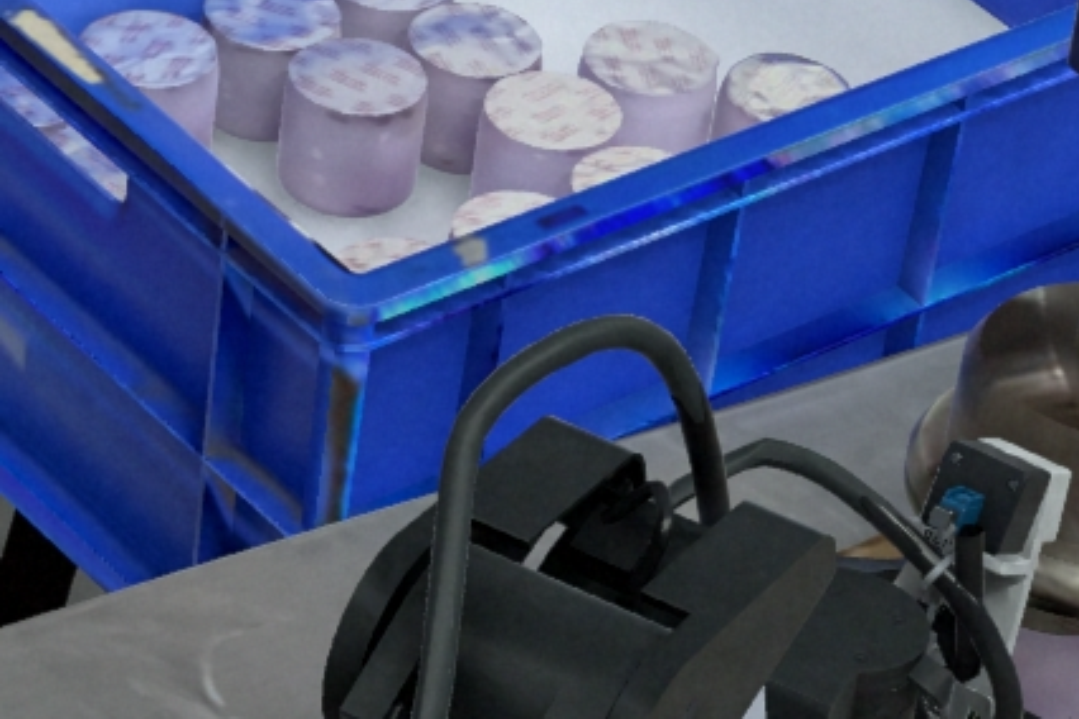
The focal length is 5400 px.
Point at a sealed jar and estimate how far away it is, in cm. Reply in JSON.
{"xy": [328, 92], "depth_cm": 238.0}
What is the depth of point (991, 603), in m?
1.768
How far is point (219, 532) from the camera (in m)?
2.121
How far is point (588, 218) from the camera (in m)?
2.054
